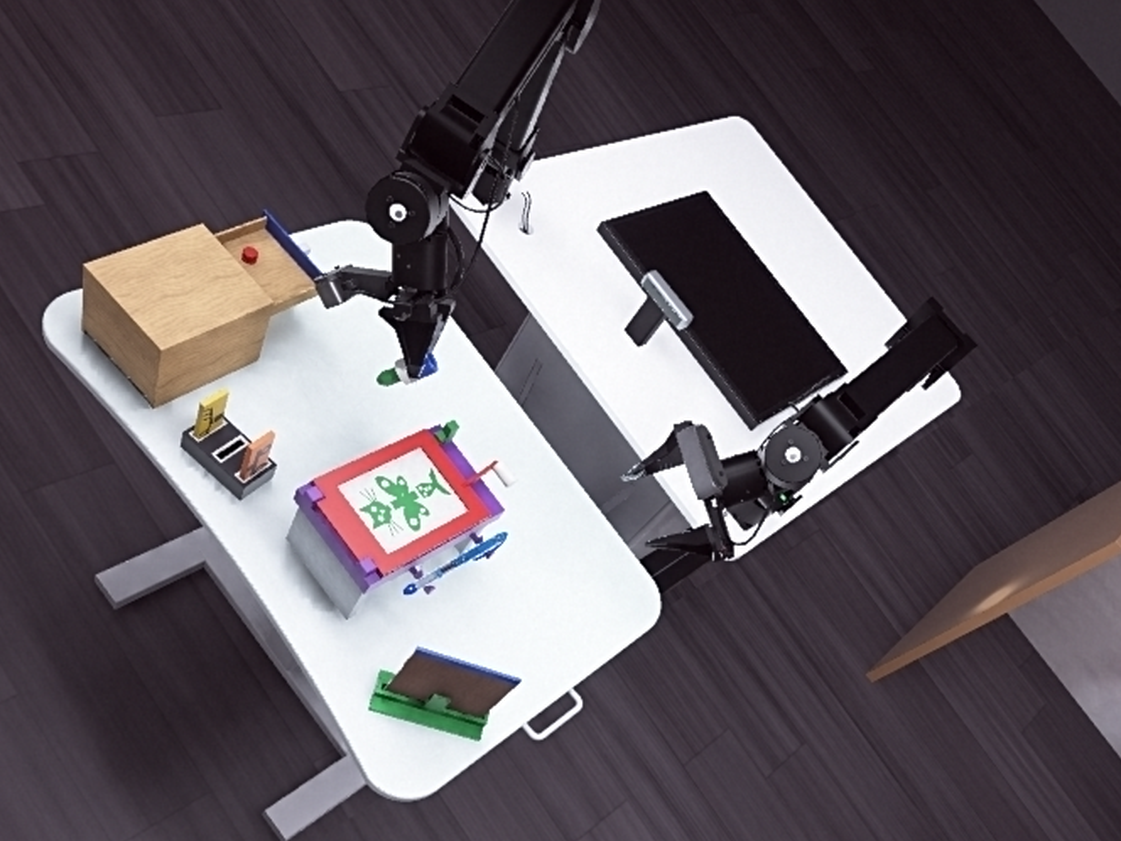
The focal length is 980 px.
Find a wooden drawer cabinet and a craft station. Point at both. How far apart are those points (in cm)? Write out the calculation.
Wooden drawer cabinet: at (218, 301), depth ≈ 110.2 cm
Craft station: at (324, 548), depth ≈ 108.2 cm
Gap in the image plane ≈ 30.5 cm
Depth gap = 110.2 - 108.2 = 2.0 cm
Straight-line distance = √(gap in the image plane² + depth gap²) = √(30.5² + 2.0²) = 30.6 cm
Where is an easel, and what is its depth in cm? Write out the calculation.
Location: (400, 706)
Edges: (373, 689), (484, 726)
Size in the image = √((484 - 373)² + (726 - 689)²) = 117 px
Physical size ≈ 13.4 cm
Distance = focal length · physical size / size in the image = 980 · 13.4 / 117 = 112.2 cm
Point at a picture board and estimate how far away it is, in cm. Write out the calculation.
Location: (492, 686)
Edges: (400, 667), (501, 699)
Size in the image = √((501 - 400)² + (699 - 667)²) = 106 px
Physical size ≈ 11.6 cm
Distance = focal length · physical size / size in the image = 980 · 11.6 / 106 = 107.2 cm
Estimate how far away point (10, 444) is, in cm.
166.8
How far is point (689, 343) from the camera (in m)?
1.486
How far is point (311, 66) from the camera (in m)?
2.397
